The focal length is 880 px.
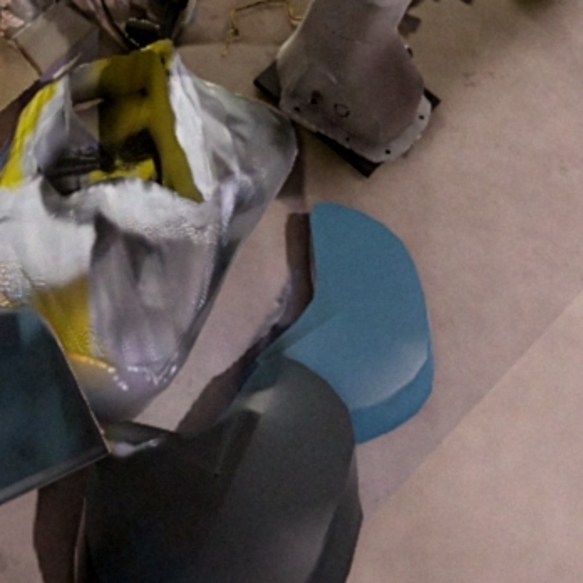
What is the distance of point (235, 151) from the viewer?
100.8 cm

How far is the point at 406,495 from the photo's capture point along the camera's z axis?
1025 mm

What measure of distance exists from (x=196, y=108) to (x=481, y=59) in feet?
1.643

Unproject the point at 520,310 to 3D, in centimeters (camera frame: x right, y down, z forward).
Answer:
(28.8, 2.3, 115.3)

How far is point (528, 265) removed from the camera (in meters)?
1.183

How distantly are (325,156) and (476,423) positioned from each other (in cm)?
38.8

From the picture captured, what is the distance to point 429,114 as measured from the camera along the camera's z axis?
1.221m

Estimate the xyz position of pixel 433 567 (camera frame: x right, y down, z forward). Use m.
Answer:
(0.154, 0.302, 1.001)

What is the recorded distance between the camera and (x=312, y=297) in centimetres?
109.1

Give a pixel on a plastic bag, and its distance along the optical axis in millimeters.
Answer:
(154, 154), 1045 millimeters

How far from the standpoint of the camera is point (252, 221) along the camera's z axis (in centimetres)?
100.8

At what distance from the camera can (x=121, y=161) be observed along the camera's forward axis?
1040 mm

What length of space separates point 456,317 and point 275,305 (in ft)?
0.758

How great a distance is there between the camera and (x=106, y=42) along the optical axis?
1161 mm

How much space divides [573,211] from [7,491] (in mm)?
824
